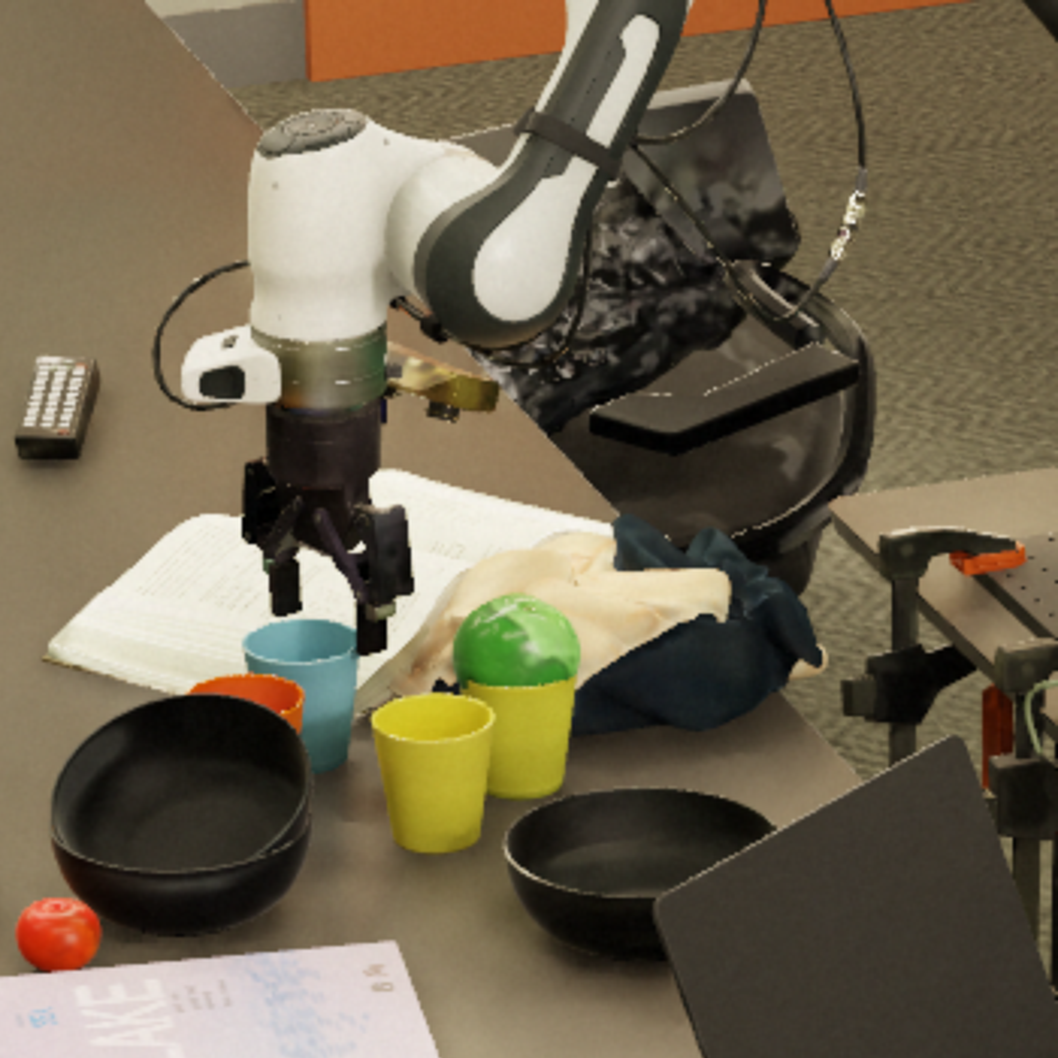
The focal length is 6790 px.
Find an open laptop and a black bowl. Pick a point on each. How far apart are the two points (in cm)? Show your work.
Open laptop: at (914, 971), depth ≈ 388.3 cm
Black bowl: at (197, 899), depth ≈ 415.5 cm
Offset in the image plane ≈ 40.7 cm
Depth offset = 415.5 - 388.3 = 27.2 cm
Total distance = sqrt(offset in the image plane^2 + depth offset^2) = sqrt(40.7^2 + 27.2^2) = 49.0 cm
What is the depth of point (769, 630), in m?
4.483
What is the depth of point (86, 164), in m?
5.624
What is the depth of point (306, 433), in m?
4.335
